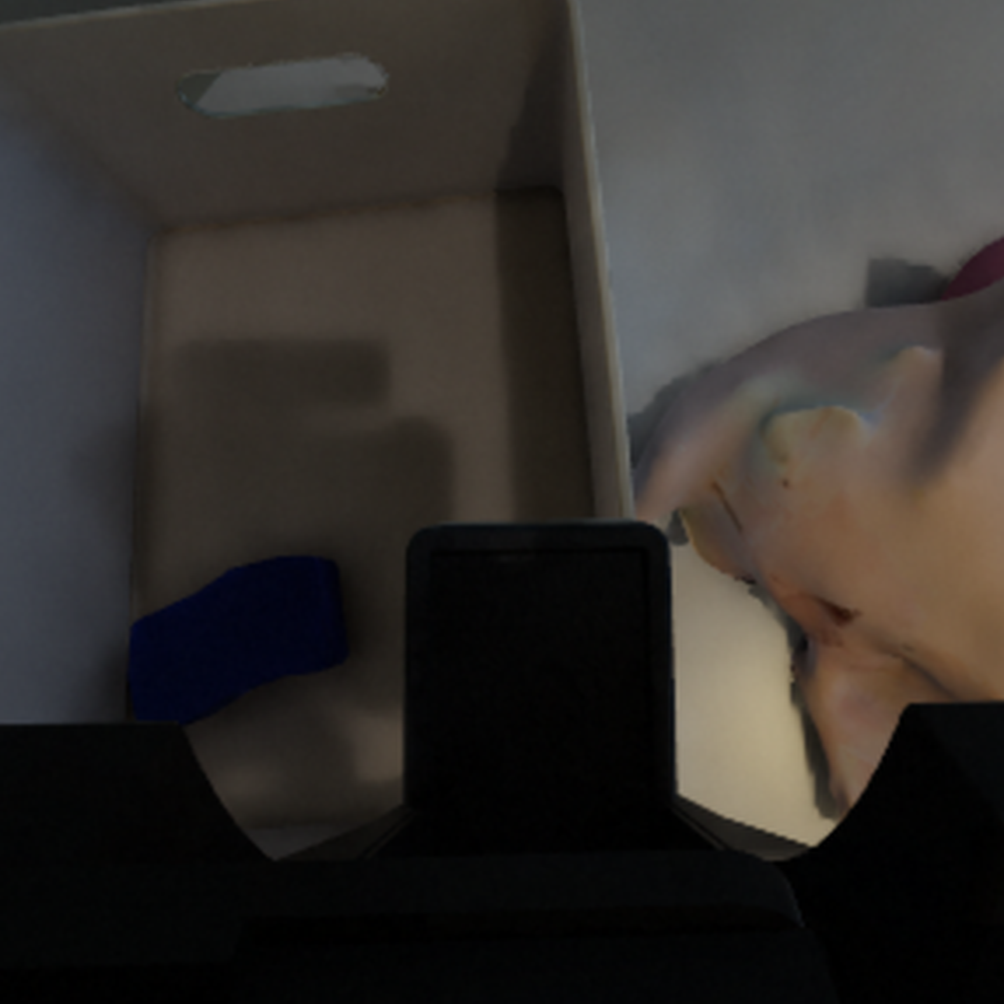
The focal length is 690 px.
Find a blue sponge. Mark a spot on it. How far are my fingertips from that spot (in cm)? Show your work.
Where the fingertips would meet: at (536, 805), depth ≈ 14.8 cm
Blue sponge: at (285, 592), depth ≈ 36.3 cm
Forward = object depth - fingertip depth = 36.3 - 14.8 = 21.5 cm
Right of the fingertips ≈ -13.4 cm
Down from the fingertips ≈ 0.5 cm
Total distance = √(forward² + right² + down²) = √(21.5² + (-13.4)² + 0.5²) = 25.3 cm
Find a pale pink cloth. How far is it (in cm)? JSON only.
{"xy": [977, 561], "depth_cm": 27.7}
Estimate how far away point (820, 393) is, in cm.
32.4
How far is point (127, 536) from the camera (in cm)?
40.0
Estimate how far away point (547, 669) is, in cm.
12.9
